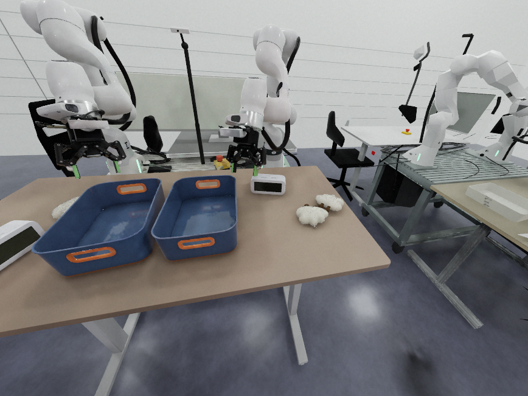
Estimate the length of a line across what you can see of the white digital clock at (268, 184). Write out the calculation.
True size ≈ 13.4 cm
Endpoints: (250, 183), (285, 185)
Size in pixels = √((285 − 250)² + (185 − 183)²) = 35 px
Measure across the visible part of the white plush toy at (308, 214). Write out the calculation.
True size ≈ 9.3 cm
Endpoints: (297, 209), (323, 221)
Size in pixels = √((323 − 297)² + (221 − 209)²) = 29 px
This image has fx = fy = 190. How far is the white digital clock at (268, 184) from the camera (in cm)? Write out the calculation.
Depth = focal length × true size / size in pixels = 190 × 13.4 / 35 = 72.7 cm
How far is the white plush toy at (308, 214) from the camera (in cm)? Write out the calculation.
Depth = focal length × true size / size in pixels = 190 × 9.3 / 29 = 60.9 cm
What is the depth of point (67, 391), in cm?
86.3
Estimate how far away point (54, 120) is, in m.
1.197
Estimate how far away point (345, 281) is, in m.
1.397
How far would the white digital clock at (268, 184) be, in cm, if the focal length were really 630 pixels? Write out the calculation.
Depth = focal length × true size / size in pixels = 630 × 13.4 / 35 = 241.2 cm
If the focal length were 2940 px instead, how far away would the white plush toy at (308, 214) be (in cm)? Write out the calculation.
Depth = focal length × true size / size in pixels = 2940 × 9.3 / 29 = 942.8 cm
